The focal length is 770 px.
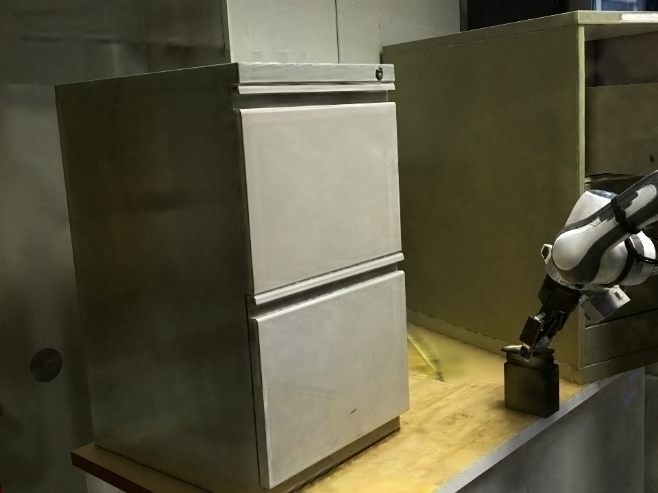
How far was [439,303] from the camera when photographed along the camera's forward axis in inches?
81.16

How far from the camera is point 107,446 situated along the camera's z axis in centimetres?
146.7

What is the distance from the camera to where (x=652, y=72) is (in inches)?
72.00

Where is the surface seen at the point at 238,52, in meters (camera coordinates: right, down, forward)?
(-0.205, -0.441, 1.757)

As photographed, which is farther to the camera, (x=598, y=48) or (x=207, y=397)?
(x=598, y=48)

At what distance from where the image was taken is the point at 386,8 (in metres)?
2.156

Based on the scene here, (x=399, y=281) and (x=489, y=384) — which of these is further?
(x=489, y=384)

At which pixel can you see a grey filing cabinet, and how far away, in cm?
(192, 189), 118.1 cm

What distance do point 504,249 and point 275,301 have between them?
794mm

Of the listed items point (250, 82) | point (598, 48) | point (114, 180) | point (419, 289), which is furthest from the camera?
point (419, 289)

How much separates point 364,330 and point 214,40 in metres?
0.817

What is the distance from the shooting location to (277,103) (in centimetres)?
116.5

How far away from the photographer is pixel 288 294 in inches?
46.58

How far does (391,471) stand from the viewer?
1.318 m

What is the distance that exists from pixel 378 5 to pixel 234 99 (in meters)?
1.158

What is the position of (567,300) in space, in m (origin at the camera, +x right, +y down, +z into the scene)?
(0.435, 0.098, 1.416)

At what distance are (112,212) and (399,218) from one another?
505 mm

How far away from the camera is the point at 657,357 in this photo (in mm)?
1762
